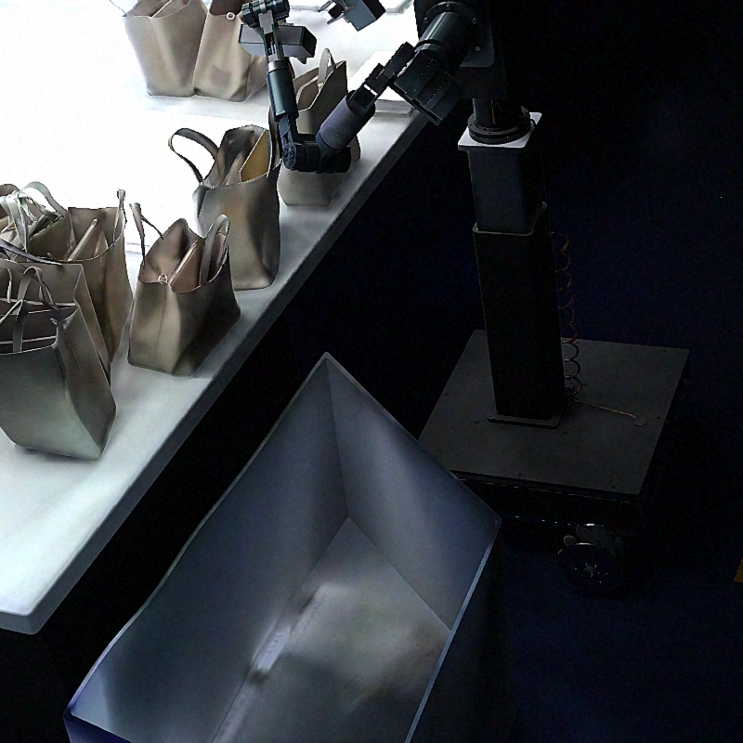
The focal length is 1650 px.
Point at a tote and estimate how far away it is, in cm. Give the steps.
Position in the image: (33, 391)
Edges: (1, 427), (90, 336)
Size in pixels = √((90 − 1)² + (427 − 336)²) = 127 px
Physical size ≈ 26.6 cm
Depth = focal length × physical size / size in pixels = 1650 × 26.6 / 127 = 345.6 cm
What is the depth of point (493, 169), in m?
3.574
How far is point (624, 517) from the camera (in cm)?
375.5
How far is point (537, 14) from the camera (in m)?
3.461
